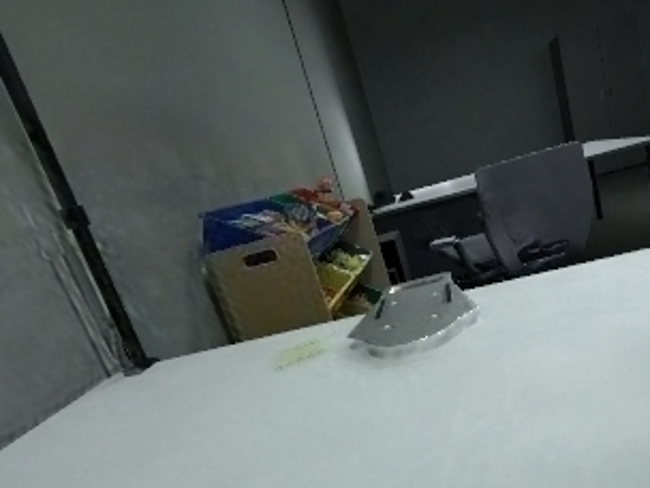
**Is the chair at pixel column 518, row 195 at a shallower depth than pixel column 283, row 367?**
no

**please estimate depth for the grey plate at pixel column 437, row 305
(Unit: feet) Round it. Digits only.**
2

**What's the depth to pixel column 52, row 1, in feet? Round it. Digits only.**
4

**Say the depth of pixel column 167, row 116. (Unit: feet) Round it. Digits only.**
5

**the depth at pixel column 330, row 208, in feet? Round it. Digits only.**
6

